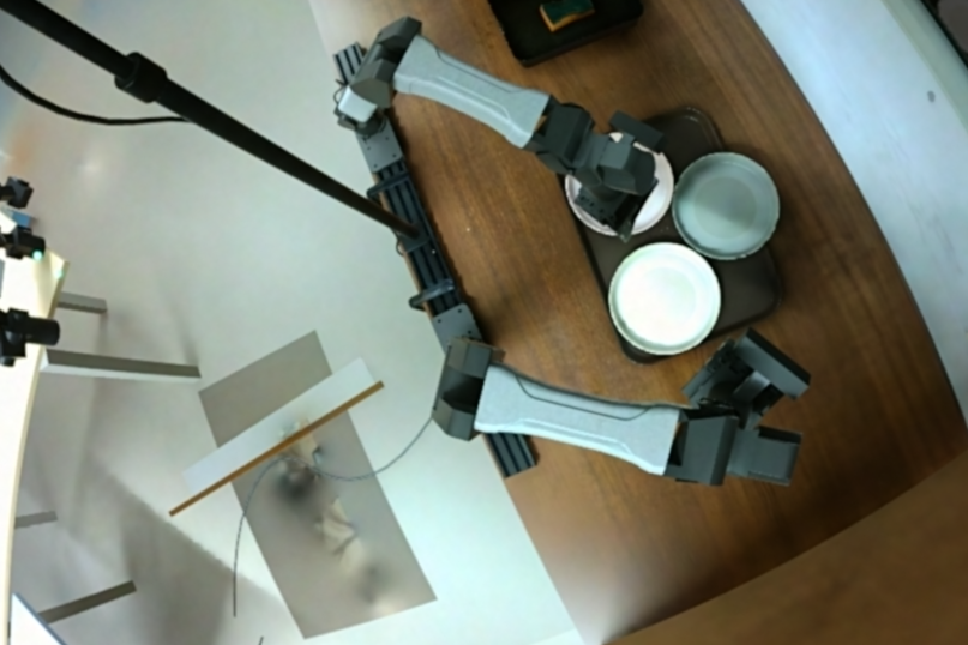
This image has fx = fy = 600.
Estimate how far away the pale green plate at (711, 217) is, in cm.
104.6
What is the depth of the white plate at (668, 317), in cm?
100.9
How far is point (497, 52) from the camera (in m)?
1.115
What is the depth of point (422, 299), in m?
1.006
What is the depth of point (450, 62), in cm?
68.0
